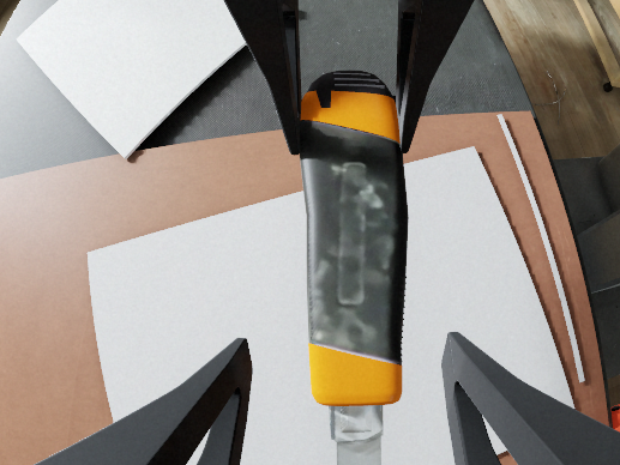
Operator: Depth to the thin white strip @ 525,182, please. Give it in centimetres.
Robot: Approximately 24.3 centimetres.
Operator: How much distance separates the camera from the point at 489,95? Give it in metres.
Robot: Approximately 0.277 metres.
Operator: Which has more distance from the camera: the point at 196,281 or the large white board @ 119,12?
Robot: The large white board @ 119,12.
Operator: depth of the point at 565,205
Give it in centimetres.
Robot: Approximately 24.4 centimetres.
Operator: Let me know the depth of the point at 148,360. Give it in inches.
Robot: Approximately 9.0 inches.
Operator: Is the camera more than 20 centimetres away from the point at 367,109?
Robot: No.
